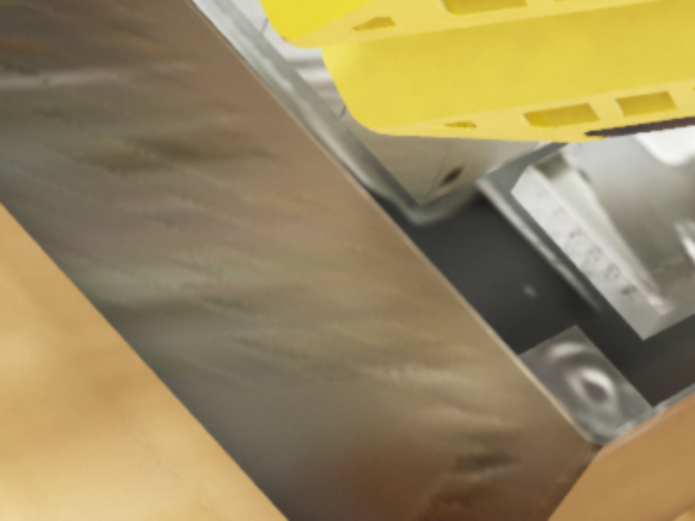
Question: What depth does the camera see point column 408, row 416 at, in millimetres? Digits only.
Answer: 421

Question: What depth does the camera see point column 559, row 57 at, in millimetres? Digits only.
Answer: 376

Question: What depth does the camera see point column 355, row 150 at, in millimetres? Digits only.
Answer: 504

